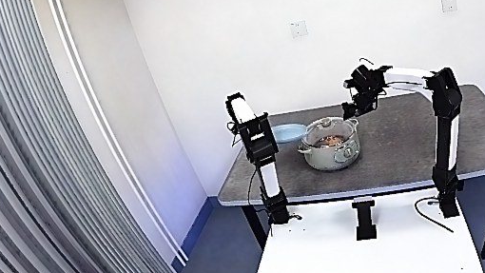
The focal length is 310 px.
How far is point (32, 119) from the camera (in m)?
1.06
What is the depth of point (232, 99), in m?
1.00
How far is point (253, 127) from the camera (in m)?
0.85
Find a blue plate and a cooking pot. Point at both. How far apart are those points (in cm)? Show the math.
Blue plate: pixel (294, 133), depth ~ 128.6 cm
Cooking pot: pixel (317, 156), depth ~ 123.9 cm
Gap across the image ~ 12.9 cm
Depth gap = 128.6 - 123.9 = 4.7 cm
Total distance = sqrt(gap across the image**2 + depth gap**2) = sqrt(12.9**2 + 4.7**2) = 13.7 cm
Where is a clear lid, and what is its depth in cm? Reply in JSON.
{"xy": [332, 134], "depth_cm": 123.1}
